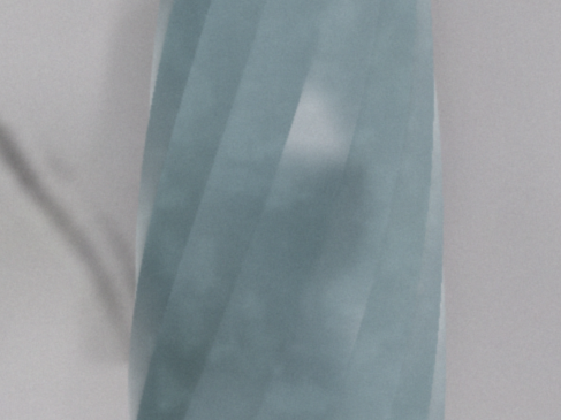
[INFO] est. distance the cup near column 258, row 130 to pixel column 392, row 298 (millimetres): 47
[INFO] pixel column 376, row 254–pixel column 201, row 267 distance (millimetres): 37
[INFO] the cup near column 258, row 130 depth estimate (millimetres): 175
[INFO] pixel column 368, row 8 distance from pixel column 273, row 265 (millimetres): 56
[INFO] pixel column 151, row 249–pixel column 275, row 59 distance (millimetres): 54
